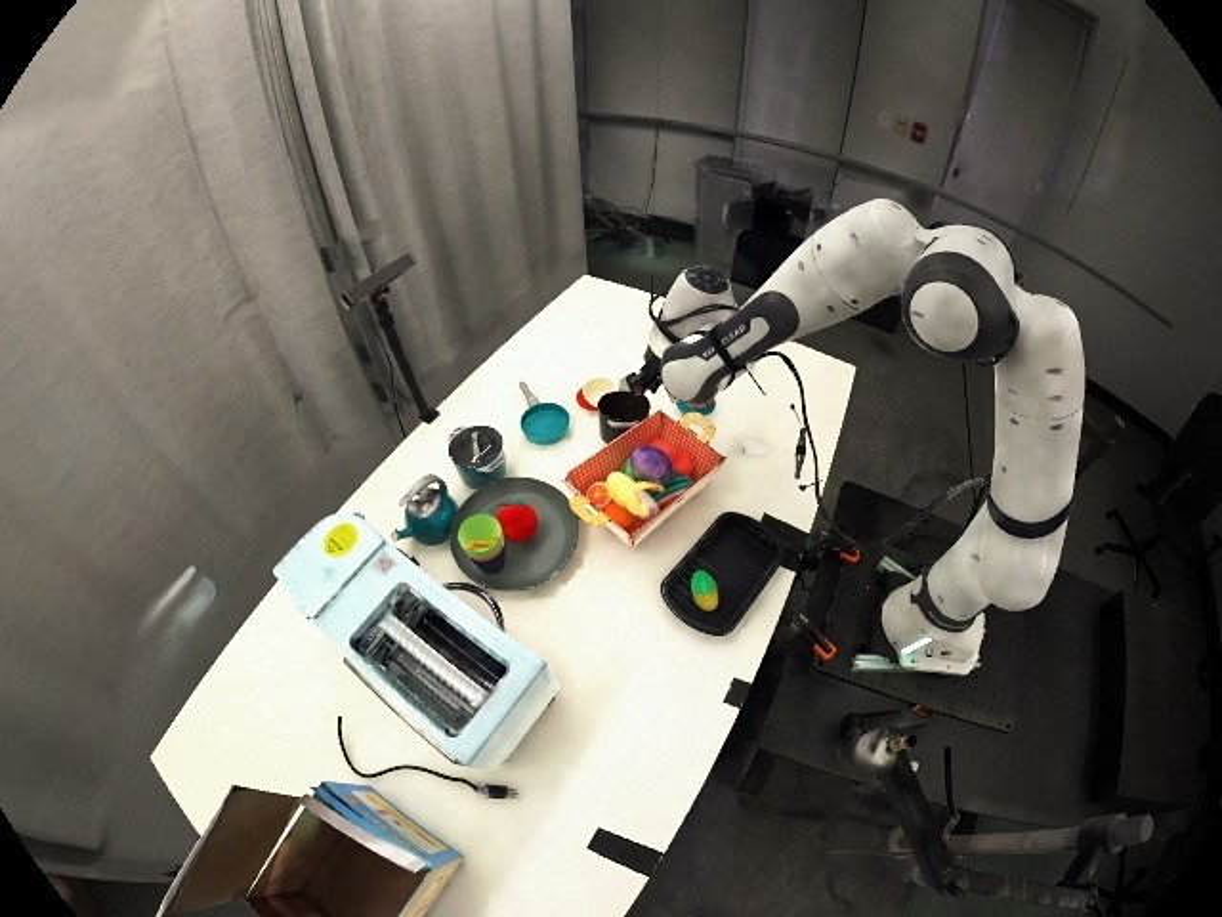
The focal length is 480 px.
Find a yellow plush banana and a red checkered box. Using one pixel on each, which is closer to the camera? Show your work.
Yellow plush banana: at (636, 495), depth ~ 87.6 cm
Red checkered box: at (697, 446), depth ~ 96.9 cm
Depths: 87.6 < 96.9
Answer: yellow plush banana
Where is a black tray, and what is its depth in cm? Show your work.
Position in the image: (755, 549)
Edges: (692, 546), (754, 599)
Span in pixels = sqrt((754 - 692)**2 + (599 - 546)**2) = 82 px
Physical span ~ 15.2 cm
Distance = focal length * physical span / span in pixels = 480 * 15.2 / 82 = 89.0 cm
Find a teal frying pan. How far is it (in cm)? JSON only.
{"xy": [539, 426], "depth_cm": 110.8}
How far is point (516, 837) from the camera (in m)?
0.587
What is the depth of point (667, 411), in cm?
114.0
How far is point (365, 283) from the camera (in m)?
0.792
